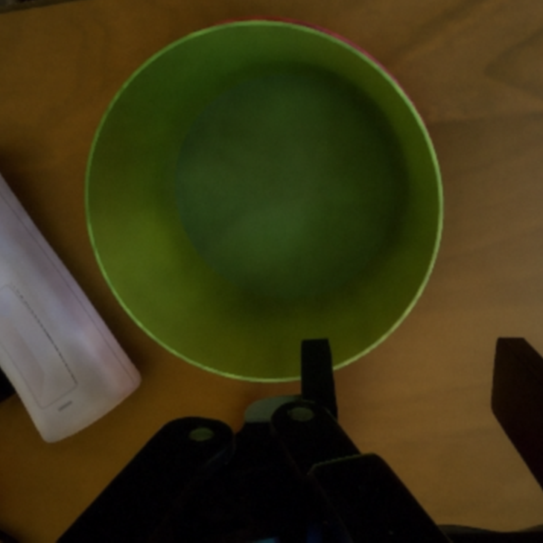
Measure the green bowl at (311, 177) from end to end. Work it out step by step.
Actual size ≈ 12.2 cm
Opposite edges: (263, 19), (263, 381)
Apparent size = 381 − 19 = 362 px
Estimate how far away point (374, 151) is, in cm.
24.4
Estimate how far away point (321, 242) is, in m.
0.25
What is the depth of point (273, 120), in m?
0.25
